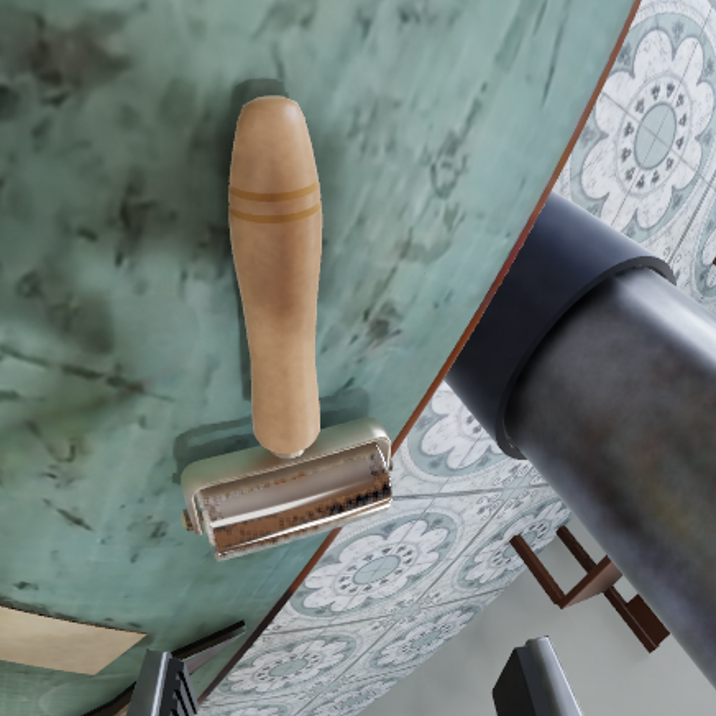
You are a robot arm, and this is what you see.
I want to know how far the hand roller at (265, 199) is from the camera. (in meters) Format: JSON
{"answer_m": 0.130}
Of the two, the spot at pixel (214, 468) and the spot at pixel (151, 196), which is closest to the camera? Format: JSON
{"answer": "spot at pixel (151, 196)"}
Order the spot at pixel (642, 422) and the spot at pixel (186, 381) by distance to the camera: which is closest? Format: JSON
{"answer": "spot at pixel (186, 381)"}
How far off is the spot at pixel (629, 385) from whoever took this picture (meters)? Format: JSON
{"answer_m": 0.292}
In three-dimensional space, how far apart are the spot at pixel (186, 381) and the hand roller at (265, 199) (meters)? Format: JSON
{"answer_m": 0.078}
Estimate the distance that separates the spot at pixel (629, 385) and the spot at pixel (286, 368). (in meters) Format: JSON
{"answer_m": 0.213}
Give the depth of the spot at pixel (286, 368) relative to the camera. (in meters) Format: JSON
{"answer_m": 0.164}
